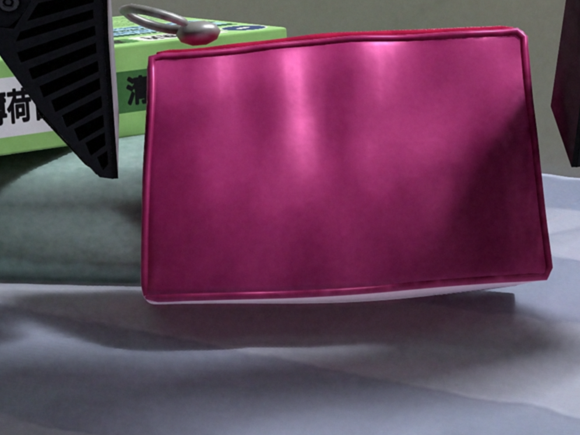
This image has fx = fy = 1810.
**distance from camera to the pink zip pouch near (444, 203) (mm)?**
429

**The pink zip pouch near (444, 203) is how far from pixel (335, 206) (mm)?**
26

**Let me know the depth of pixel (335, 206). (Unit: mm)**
426

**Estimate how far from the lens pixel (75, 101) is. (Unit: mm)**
411

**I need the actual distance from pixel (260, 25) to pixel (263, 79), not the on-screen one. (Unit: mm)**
87

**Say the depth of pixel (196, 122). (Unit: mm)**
432

